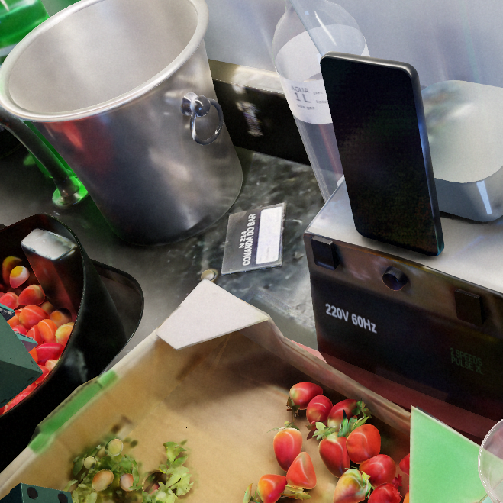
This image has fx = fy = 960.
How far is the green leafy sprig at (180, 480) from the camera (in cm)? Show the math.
Actual size: about 1.9 cm
Endpoints: (175, 488), (188, 469)
Size in pixels = sqrt((188 - 175)^2 + (488 - 469)^2) = 23 px
Distance = focal length * actual size / size in pixels = 960 * 1.9 / 23 = 79.3 cm
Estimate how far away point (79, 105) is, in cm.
107.0
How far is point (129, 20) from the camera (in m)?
1.05
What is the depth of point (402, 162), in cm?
65.2
